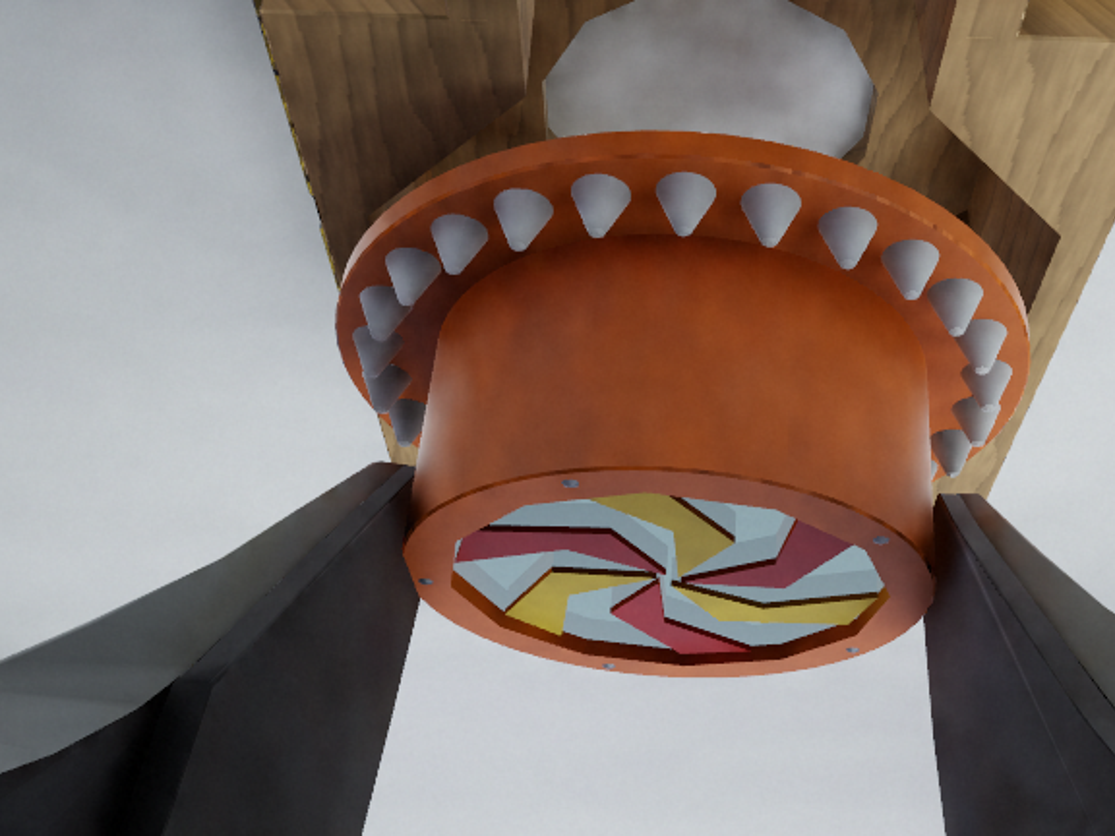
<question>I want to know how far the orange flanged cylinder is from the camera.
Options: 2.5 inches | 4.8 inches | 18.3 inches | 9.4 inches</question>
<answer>4.8 inches</answer>
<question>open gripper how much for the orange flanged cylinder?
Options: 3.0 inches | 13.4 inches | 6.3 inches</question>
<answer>3.0 inches</answer>
